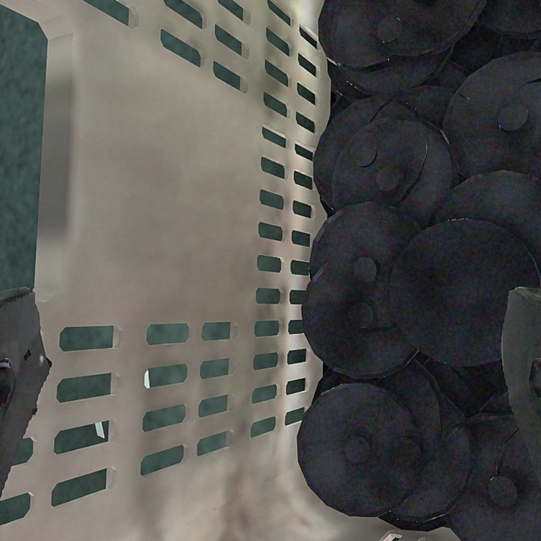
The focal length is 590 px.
Depth check: which is nearer the camera, the spot at pixel 322,334 or the black disc at pixel 474,270?
=> black disc at pixel 474,270
Which sits closer to the camera, the spot at pixel 449,382 or the spot at pixel 101,465, in this frame?
=> spot at pixel 101,465
Which is nearer to us in this shot, the spot at pixel 237,228 or the spot at pixel 356,88?
=> spot at pixel 237,228
How far does the camera sit from the spot at pixel 418,527 (mm)? Just the number.
=> 303
Compute the depth of the spot at pixel 367,224 in camera coordinates. Measure in mm. Just the number.
=> 301
